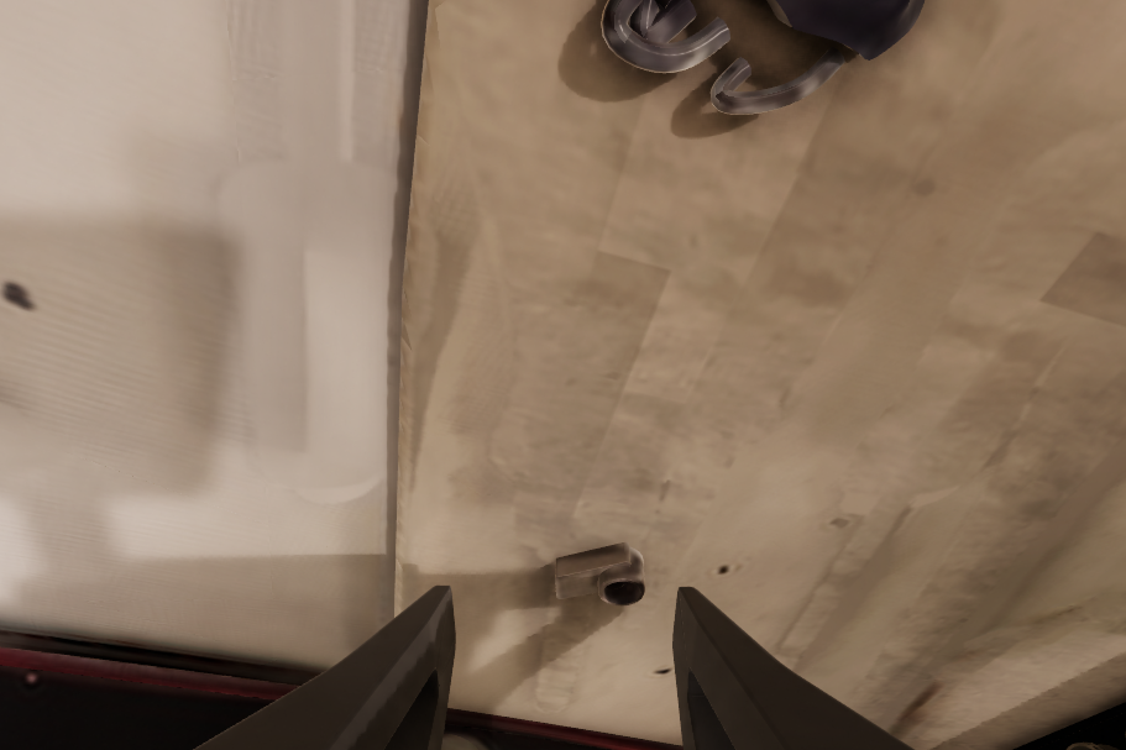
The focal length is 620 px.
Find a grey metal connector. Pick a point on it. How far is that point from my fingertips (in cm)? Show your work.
Where the fingertips would meet: at (564, 613), depth ≈ 11.5 cm
Grey metal connector: at (614, 570), depth ≈ 11.6 cm
Ahead = object depth - fingertip depth = 11.6 - 11.5 = 0.1 cm
Right of the fingertips ≈ 0.9 cm
Down from the fingertips ≈ -0.8 cm
Distance = √(ahead² + right² + down²) = √(0.1² + 0.9² + (-0.8)²) = 1.2 cm
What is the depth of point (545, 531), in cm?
11.7
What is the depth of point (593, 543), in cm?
11.9
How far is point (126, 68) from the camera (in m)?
0.074
